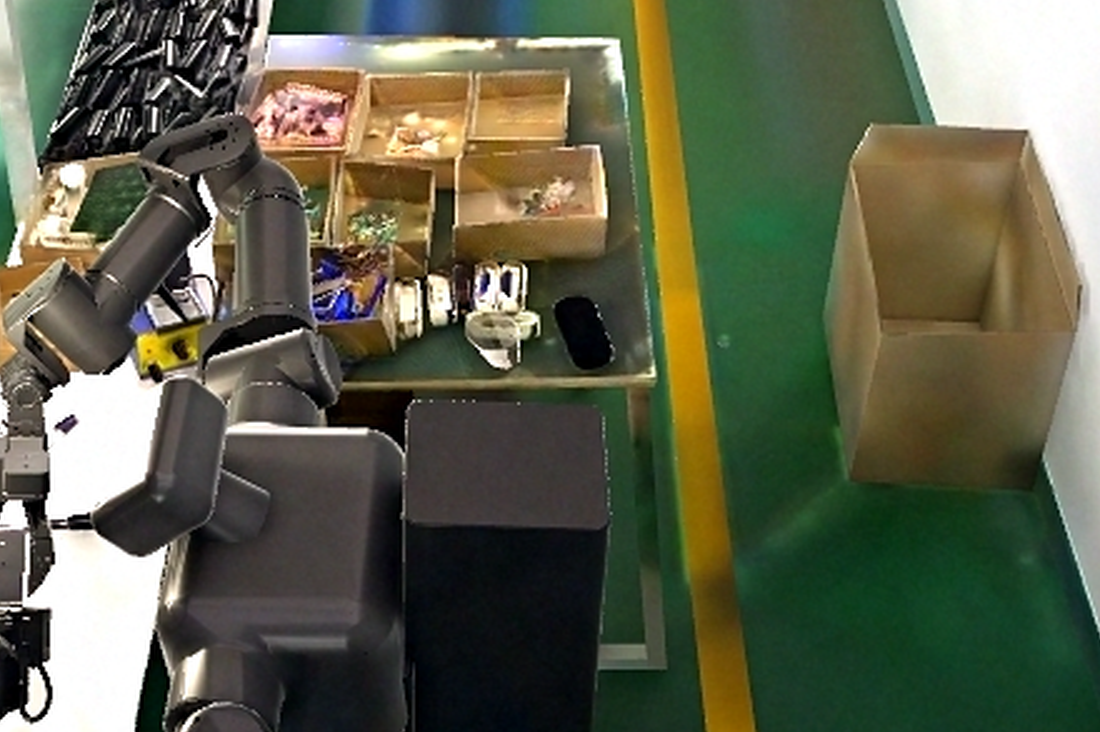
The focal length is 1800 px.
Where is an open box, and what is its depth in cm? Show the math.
Location: (476, 203)
Endpoints: (455, 210), (604, 199)
Size in pixels = √((604 - 455)² + (210 - 199)²) = 149 px
Actual size ≈ 23.0 cm
Distance = focal length × actual size / size in pixels = 1800 × 23.0 / 149 = 277.9 cm
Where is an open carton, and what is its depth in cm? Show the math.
Location: (933, 380)
Endpoints: (942, 486), (961, 127)
Size in pixels = √((961 - 942)² + (486 - 127)²) = 360 px
Actual size ≈ 66.1 cm
Distance = focal length × actual size / size in pixels = 1800 × 66.1 / 360 = 330.5 cm
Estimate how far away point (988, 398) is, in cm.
315.6
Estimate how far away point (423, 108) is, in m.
3.015
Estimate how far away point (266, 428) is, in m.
1.770
